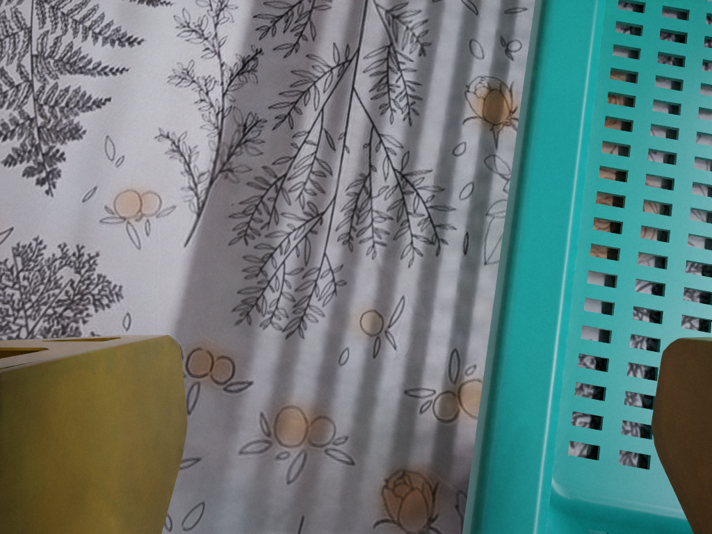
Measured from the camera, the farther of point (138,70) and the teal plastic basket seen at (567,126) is point (138,70).
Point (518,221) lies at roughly 11.8 cm from the camera.
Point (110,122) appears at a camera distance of 23.6 cm.
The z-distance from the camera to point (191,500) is 21.0 cm.
